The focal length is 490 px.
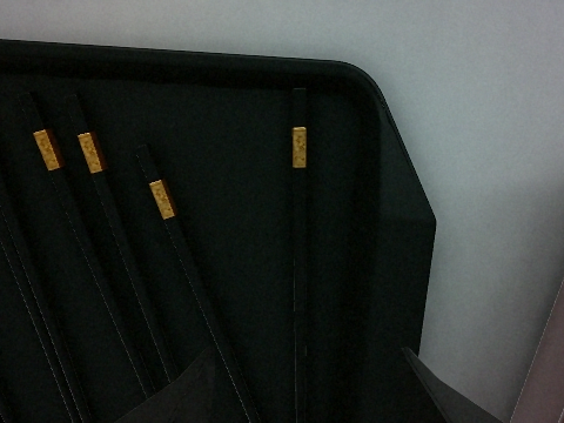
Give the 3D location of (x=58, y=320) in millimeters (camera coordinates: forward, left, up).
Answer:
(275, 122, -59)

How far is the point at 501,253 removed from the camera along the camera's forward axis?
0.837 feet

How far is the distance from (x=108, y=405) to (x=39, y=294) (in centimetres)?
7.7

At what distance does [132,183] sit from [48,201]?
4.5 centimetres

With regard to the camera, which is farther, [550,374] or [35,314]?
[35,314]

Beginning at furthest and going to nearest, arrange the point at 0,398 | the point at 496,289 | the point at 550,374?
the point at 0,398 → the point at 496,289 → the point at 550,374

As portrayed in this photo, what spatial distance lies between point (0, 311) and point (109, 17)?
6.62 inches

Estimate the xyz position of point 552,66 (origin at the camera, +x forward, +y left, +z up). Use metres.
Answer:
(0.230, -0.129, 0.069)

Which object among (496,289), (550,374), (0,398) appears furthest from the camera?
(0,398)

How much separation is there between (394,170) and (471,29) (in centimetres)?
7.7

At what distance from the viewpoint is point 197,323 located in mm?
271

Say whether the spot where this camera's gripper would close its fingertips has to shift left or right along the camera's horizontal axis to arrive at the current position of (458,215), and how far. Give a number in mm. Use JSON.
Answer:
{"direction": "right", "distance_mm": 82}

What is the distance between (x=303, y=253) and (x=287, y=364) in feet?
0.226

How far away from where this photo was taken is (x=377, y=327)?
0.778 ft

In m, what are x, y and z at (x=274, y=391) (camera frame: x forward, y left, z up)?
(0.279, 0.004, -0.102)

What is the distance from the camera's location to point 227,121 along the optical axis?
0.242m

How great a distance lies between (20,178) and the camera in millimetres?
256

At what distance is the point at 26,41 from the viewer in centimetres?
22.8

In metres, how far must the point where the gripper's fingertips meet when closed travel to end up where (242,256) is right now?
0.084

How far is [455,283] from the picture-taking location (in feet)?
0.856

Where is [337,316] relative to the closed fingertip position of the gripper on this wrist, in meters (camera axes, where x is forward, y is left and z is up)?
(0.076, -0.020, 0.001)

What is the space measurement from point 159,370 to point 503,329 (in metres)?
0.192

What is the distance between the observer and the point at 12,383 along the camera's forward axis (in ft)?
0.942

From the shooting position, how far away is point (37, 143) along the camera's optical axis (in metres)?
0.251

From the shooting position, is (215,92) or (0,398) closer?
(215,92)

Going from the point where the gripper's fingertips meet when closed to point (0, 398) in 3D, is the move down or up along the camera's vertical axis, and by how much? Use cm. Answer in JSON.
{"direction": "down", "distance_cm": 4.8}
